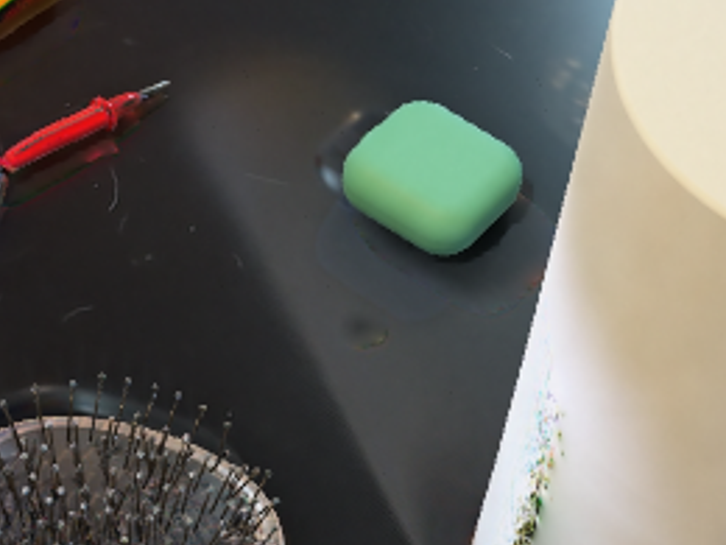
the mint green earbud case at (445, 185)-the point at (640, 314) closer to camera - The point at (640, 314)
lens-to-point at (632, 462) distance - 694 mm
the point at (484, 518) z-depth - 798 mm
the point at (135, 493) range from camera - 818 mm
the point at (4, 521) depth from viewpoint - 806 mm
the point at (235, 482) distance from lens - 821 mm
